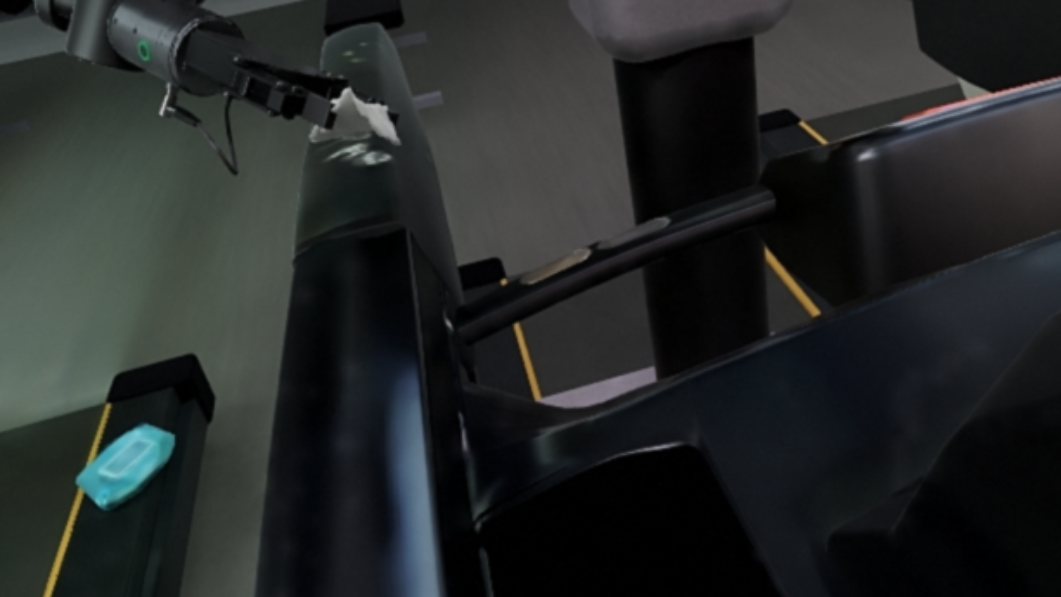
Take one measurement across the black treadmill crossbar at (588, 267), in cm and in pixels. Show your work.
Actual size ≈ 21.7 cm
Opposite edges: (453, 335), (753, 185)
Size in pixels = sqrt((753 - 453)^2 + (335 - 185)^2) = 335 px
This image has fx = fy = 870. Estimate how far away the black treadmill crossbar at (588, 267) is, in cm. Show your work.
Distance = focal length * actual size / size in pixels = 870 * 21.7 / 335 = 56.4 cm
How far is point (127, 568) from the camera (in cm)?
146.1
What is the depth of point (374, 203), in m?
0.577
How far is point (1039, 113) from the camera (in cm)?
43.8
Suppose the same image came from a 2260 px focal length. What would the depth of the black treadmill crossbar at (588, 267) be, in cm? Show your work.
Distance = focal length * actual size / size in pixels = 2260 * 21.7 / 335 = 146.4 cm
